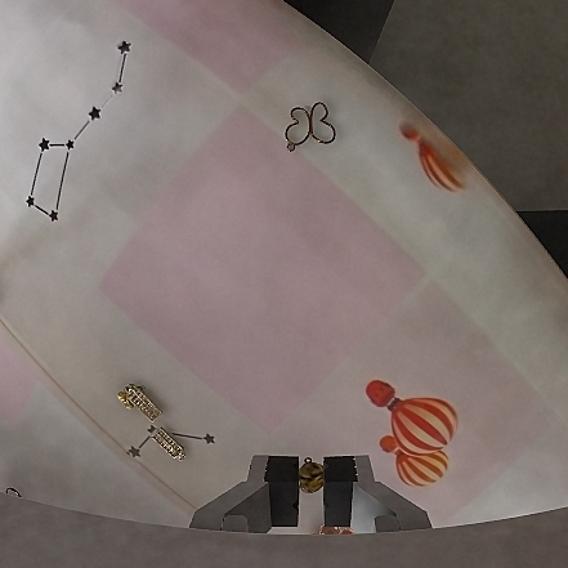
### Looking at this photo, what's the depth of the surface at (x=325, y=56)? A rough figure will do.
0.15 m.

### Looking at this photo, what's the depth of the surface at (x=58, y=30)? A rough figure will do.
0.15 m.

### Looking at this photo, what's the depth of the surface at (x=236, y=16)? A rough figure will do.
0.15 m.

### Looking at this photo, what's the depth of the surface at (x=566, y=211)? A rough figure will do.
0.42 m.

### Looking at this photo, what's the depth of the surface at (x=539, y=380)? A rough figure will do.
0.17 m.

### Looking at this photo, what's the depth of the surface at (x=63, y=23)? A rough figure will do.
0.15 m.

